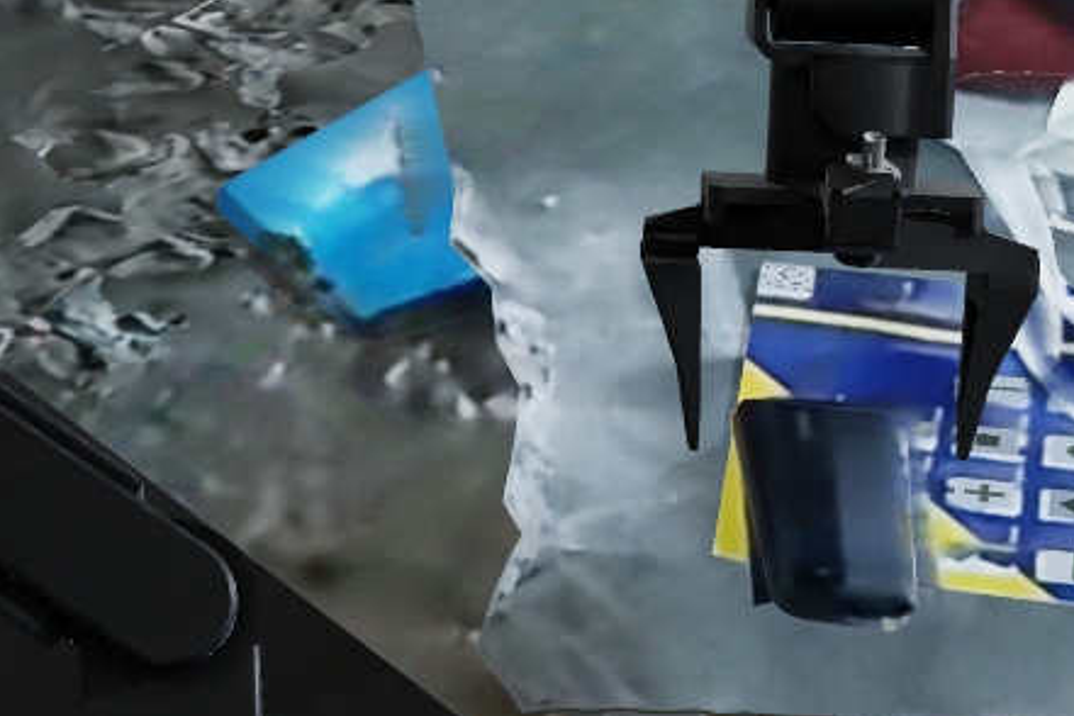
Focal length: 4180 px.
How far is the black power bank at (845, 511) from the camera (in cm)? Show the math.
Real size ~ 6.3 cm
Edges: (745, 518), (910, 508)
Size in pixels = sqrt((910 - 745)**2 + (518 - 508)**2) = 165 px
Depth = focal length * real size / size in pixels = 4180 * 6.3 / 165 = 159.6 cm
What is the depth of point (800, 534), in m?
1.57
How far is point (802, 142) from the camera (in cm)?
153.1
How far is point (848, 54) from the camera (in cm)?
151.6
